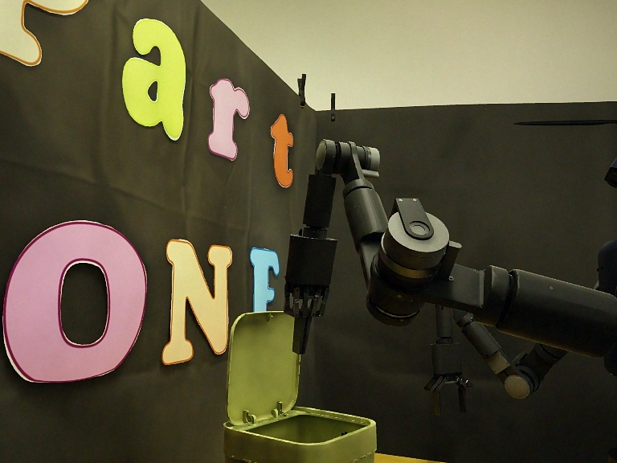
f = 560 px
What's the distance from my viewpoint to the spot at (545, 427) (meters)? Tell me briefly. Looks like 2.03 meters.
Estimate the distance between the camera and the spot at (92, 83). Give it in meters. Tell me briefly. The camera is 1.04 meters from the spot at (92, 83).
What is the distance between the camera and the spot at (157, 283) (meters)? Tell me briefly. Close to 1.22 meters.
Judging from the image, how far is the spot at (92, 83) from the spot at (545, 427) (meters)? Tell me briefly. About 1.89 meters apart.
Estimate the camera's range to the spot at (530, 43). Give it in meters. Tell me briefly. 2.37 meters or so.
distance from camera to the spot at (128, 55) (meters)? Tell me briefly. Somewhere near 1.19 meters.
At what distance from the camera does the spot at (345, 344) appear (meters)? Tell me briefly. The depth is 2.19 meters.
